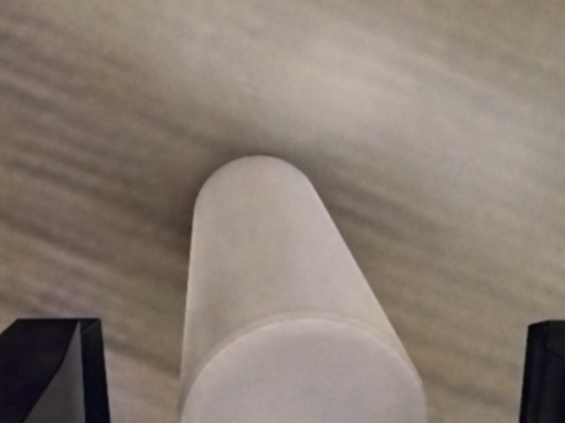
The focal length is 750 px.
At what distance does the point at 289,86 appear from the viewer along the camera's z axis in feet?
0.537

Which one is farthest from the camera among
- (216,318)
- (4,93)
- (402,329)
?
(402,329)

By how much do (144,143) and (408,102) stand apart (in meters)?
0.059

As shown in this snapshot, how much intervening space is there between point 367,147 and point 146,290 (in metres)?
0.061

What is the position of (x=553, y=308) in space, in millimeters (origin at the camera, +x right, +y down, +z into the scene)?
(65, 23, 184)

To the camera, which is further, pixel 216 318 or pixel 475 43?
pixel 475 43

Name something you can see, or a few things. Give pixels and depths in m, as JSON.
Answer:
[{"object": "tall wooden cylinder", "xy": [310, 344], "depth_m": 0.082}]

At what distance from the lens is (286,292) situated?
0.087 meters

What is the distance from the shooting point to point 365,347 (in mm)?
82

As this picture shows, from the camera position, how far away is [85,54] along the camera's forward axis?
0.517 feet

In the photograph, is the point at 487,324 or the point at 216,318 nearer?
the point at 216,318

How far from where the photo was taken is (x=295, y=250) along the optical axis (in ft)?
0.336

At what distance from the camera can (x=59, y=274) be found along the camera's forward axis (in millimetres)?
170

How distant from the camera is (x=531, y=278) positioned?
0.181 meters

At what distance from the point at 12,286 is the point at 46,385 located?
11.1cm

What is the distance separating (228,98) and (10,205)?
0.055 metres

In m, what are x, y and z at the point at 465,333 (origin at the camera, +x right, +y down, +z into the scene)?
(0.044, 0.030, 0.183)

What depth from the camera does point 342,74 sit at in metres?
0.164
